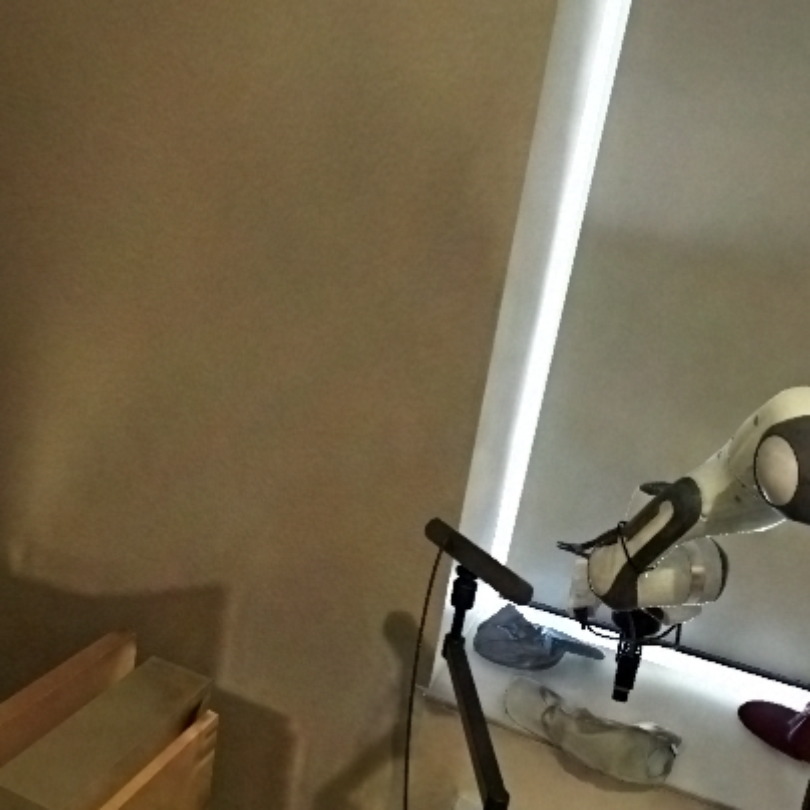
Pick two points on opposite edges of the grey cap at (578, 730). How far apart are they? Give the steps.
True size ≈ 27.1 cm
Opposite edges: (505, 704), (673, 765)
Size in the image = √((673 - 505)² + (765 - 704)²) = 179 px
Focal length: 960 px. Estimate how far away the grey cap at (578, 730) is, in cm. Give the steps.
Distance from the camera = focal length × true size / size in the image = 960 × 27.1 / 179 = 145.3 cm
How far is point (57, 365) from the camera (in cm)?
181.5
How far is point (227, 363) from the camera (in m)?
1.66
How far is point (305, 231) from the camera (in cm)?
155.3
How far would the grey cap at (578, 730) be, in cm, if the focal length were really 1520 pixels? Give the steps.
Distance from the camera = focal length × true size / size in the image = 1520 × 27.1 / 179 = 230.1 cm
